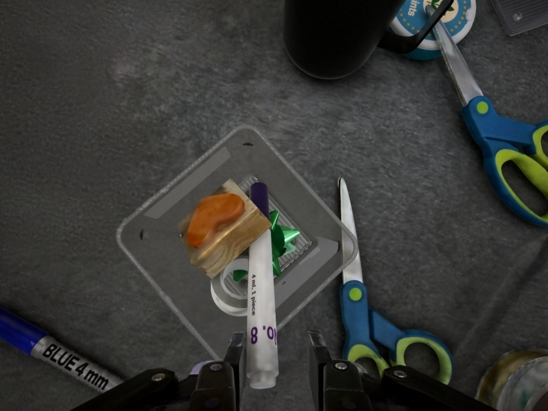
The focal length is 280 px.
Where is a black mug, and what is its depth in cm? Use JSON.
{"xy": [329, 32], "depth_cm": 18.4}
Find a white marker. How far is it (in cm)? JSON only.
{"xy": [266, 335], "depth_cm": 13.8}
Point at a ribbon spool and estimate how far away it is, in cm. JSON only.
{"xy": [501, 378], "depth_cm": 21.8}
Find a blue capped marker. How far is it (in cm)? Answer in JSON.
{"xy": [45, 352], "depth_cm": 20.6}
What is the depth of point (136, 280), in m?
0.23
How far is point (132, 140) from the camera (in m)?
0.24
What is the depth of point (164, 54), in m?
0.25
